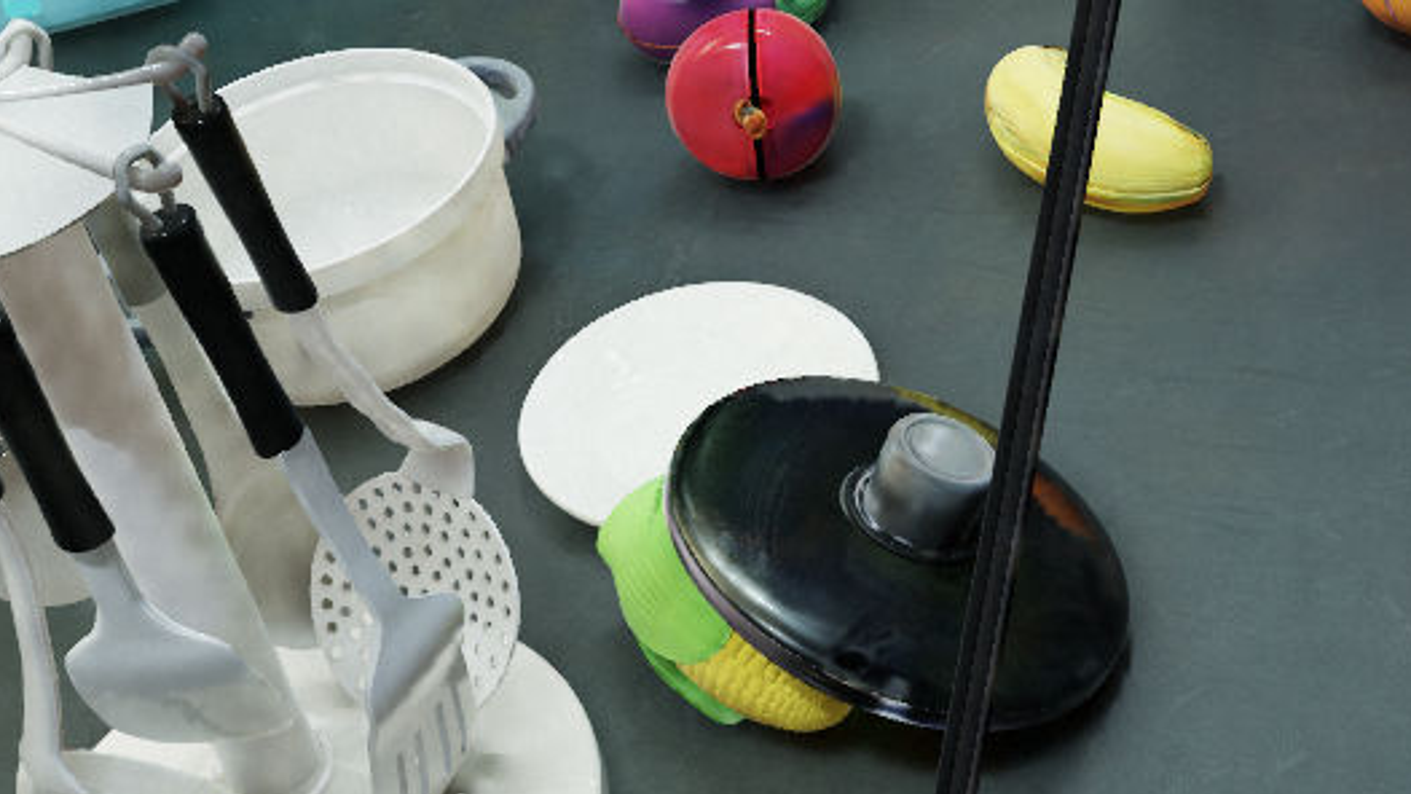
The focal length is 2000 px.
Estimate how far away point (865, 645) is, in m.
0.423
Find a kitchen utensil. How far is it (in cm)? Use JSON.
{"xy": [202, 122], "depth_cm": 35.5}
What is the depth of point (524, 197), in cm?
65.0
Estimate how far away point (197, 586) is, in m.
0.395
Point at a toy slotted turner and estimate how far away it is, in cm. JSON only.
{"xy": [406, 712], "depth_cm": 40.1}
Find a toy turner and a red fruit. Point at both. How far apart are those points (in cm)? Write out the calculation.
Toy turner: pixel (173, 698), depth ~ 38.2 cm
Red fruit: pixel (725, 124), depth ~ 60.6 cm
Gap in the image plane ~ 18.0 cm
Depth gap = 60.6 - 38.2 = 22.4 cm
Straight-line distance = sqrt(gap in the image plane**2 + depth gap**2) = sqrt(18.0**2 + 22.4**2) = 28.7 cm
